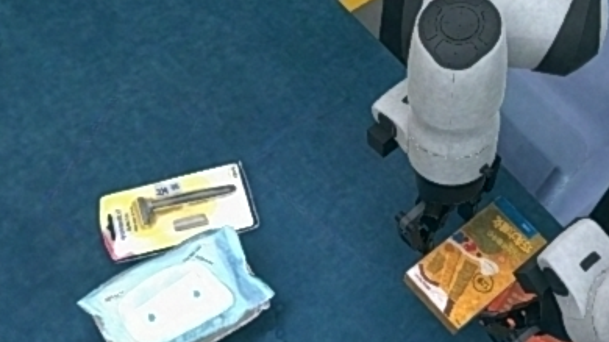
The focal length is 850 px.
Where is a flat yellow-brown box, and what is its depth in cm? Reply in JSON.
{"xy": [441, 275], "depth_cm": 96.3}
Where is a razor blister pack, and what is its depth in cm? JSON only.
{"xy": [189, 216], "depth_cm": 110.4}
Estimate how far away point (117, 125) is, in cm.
115.5
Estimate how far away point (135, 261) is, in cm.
108.6
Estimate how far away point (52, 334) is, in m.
1.050
